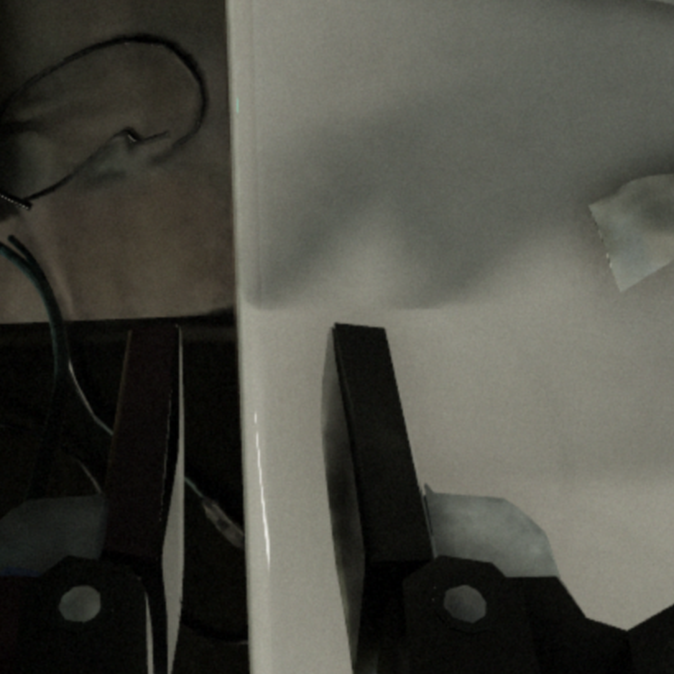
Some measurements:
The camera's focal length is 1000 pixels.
What's the camera's distance to the long white paper wrapper at (650, 229) in millimetres?
149 mm.
Which would the camera see as farther away: the dark teal cable at (28, 270) or the point at (388, 638)?
The dark teal cable at (28, 270).
Please tell me the depth of the point at (158, 50) as seen from the camera. (in millimetres)
958 mm.
Which is further into the scene, the point at (567, 660) or the point at (101, 43)?
The point at (101, 43).
